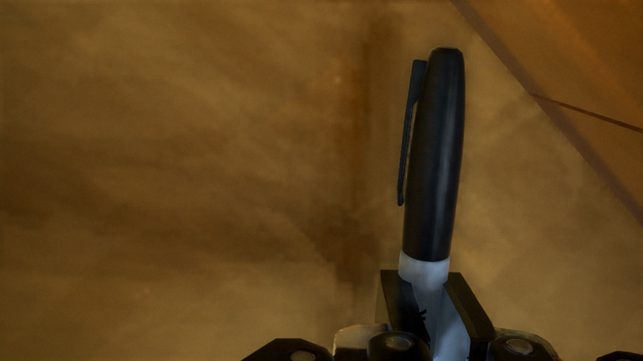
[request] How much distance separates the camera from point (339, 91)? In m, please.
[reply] 0.179 m.
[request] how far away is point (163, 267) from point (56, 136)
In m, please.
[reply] 0.047 m.
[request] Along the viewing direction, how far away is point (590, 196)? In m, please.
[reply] 0.190 m.
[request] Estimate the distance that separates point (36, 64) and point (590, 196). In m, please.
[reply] 0.158 m.
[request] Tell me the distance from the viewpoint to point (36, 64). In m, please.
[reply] 0.173 m.
